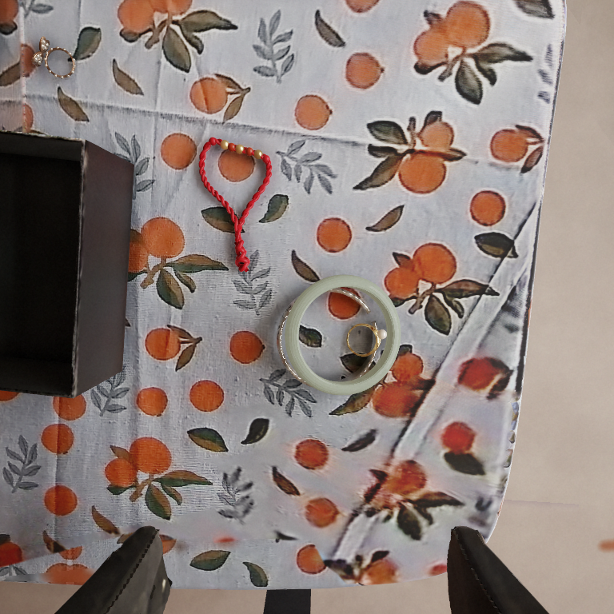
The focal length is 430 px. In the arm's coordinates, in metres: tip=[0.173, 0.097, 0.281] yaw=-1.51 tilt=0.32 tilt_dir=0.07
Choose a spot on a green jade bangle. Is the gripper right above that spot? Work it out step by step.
Green jade bangle: pixel (315, 379)
Going straight down, the gripper lands at: (312, 351)
Gap right in the picture ≈ 0.001 m
Gap up in the picture ≈ -0.011 m
Picture right, in the arm's axes = (cos(yaw), sin(yaw)) = (cos(-1.51), sin(-1.51)) = (0.061, -0.998)
Picture up, in the arm's axes = (-sin(yaw), cos(yaw)) = (0.998, 0.061)
Move = gap right × picture right + gap up × picture up = 0.001 × (0.061, -0.998) + (-0.011) × (0.998, 0.061) = (-0.011, -0.002) m
New position = tip + move = (0.173, 0.097) + (-0.011, -0.002) = (0.162, 0.095) m
Length of the move = √((-0.011)² + (-0.002)²) = 0.011 m
Lined up (within 0.02 m)? 0.011 < 0.02, so yes
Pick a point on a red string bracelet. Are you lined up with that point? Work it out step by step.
Red string bracelet: pixel (215, 141)
Going straight down, the gripper lands at: (312, 351)
Gap right in the picture ≈ -0.059 m
Gap up in the picture ≈ 0.131 m
Picture right, in the arm's axes = (cos(yaw), sin(yaw)) = (cos(-1.51), sin(-1.51)) = (0.061, -0.998)
Picture up, in the arm's axes = (-sin(yaw), cos(yaw)) = (0.998, 0.061)
Move = gap right × picture right + gap up × picture up = -0.059 × (0.061, -0.998) + 0.131 × (0.998, 0.061) = (0.127, 0.067) m
New position = tip + move = (0.173, 0.097) + (0.127, 0.067) = (0.300, 0.164) m
Length of the move = √(0.127² + 0.067²) = 0.144 m
Lined up (within 0.02 m)? 0.144 ≥ 0.02, so no
